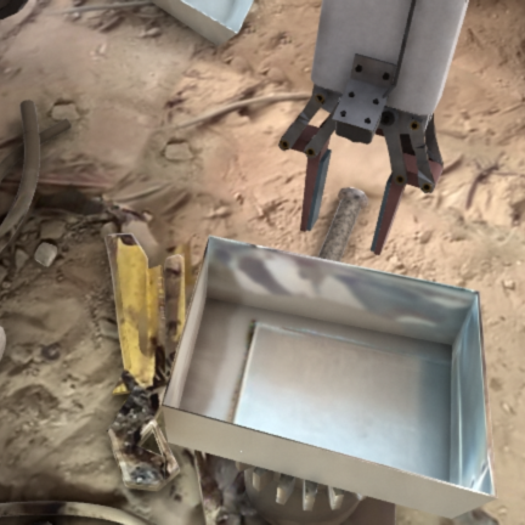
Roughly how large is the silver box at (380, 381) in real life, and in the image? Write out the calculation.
Real size ≈ 18.1 cm
Endpoints: (182, 328), (489, 411)
Size in the image = √((489 - 182)² + (411 - 328)²) = 318 px
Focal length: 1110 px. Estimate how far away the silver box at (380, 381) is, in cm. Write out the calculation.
Distance from the camera = focal length · real size / size in the image = 1110 · 18.1 / 318 = 63.2 cm
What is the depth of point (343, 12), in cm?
68.2
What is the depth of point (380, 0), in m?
0.67
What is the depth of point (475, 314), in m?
0.62
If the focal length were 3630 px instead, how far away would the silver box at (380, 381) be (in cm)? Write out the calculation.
Distance from the camera = focal length · real size / size in the image = 3630 · 18.1 / 318 = 206.6 cm
